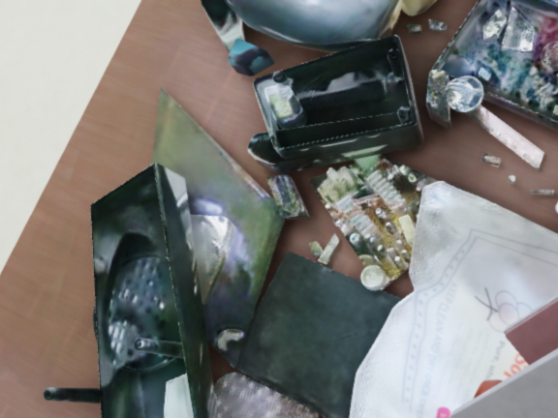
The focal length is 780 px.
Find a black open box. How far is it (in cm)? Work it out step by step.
Position in the image: (365, 80)
Endpoints: (264, 120), (413, 88)
Apparent size = √((413 − 264)² + (120 − 88)²) = 152 px
Actual size ≈ 10.6 cm
Depth = focal length × actual size ÷ apparent size = 780 × 10.6 ÷ 152 = 54.4 cm
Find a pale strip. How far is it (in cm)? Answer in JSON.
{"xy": [511, 135], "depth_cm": 53.9}
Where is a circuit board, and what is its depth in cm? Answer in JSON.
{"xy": [362, 202], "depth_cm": 55.1}
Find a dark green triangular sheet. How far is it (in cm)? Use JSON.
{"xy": [232, 293], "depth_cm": 55.2}
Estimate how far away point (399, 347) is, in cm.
49.5
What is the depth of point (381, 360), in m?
0.500
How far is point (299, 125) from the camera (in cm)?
56.2
